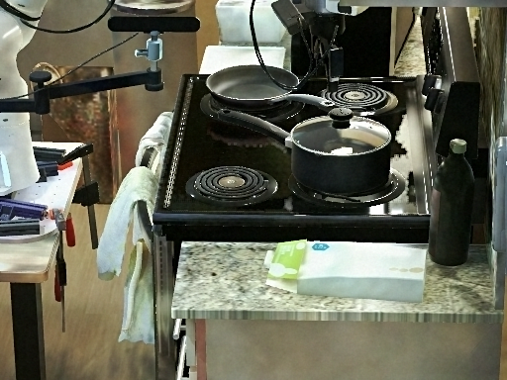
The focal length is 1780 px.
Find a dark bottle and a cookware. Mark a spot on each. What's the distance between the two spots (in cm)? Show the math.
Dark bottle: pixel (455, 200), depth ≈ 340.9 cm
Cookware: pixel (361, 140), depth ≈ 360.7 cm
Gap across the image ≈ 20.5 cm
Depth gap = 360.7 − 340.9 = 19.8 cm
Distance = √(gap across the image² + depth gap²) = √(20.5² + 19.8²) = 28.5 cm
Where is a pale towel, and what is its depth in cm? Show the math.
Position in the image: (139, 179)
Edges: (98, 277), (151, 171)
Apparent size = √((151 − 98)² + (277 − 171)²) = 119 px
Physical size ≈ 27.3 cm
Depth = focal length × physical size ÷ apparent size = 1780 × 27.3 ÷ 119 = 408.4 cm
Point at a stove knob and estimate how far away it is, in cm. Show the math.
Position in the image: (438, 99)
Edges: (430, 111), (438, 89)
Apparent size = √((438 − 430)² + (111 − 89)²) = 23 px
Physical size ≈ 4.7 cm
Depth = focal length × physical size ÷ apparent size = 1780 × 4.7 ÷ 23 = 363.7 cm
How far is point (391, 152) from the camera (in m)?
3.84
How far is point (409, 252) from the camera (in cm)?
341.4
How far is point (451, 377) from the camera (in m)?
3.40
